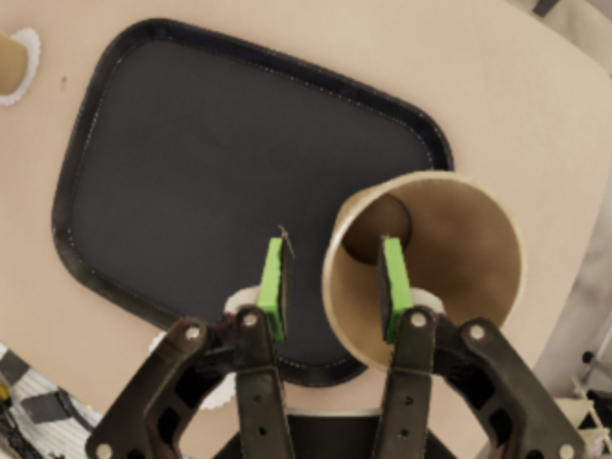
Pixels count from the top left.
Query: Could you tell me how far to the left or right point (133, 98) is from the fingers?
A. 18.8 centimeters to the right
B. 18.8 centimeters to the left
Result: B. 18.8 centimeters to the left
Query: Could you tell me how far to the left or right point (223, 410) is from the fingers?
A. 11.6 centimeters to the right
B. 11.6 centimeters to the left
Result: B. 11.6 centimeters to the left
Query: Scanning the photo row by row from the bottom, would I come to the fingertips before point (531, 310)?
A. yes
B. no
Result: B. no
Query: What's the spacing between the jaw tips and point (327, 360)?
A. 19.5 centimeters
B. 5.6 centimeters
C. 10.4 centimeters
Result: A. 19.5 centimeters
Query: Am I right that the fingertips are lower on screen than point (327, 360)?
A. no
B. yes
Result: A. no
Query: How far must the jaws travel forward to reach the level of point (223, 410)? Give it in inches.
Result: 0.8 inches.
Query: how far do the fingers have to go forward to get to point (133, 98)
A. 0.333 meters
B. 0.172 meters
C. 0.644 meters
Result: B. 0.172 meters
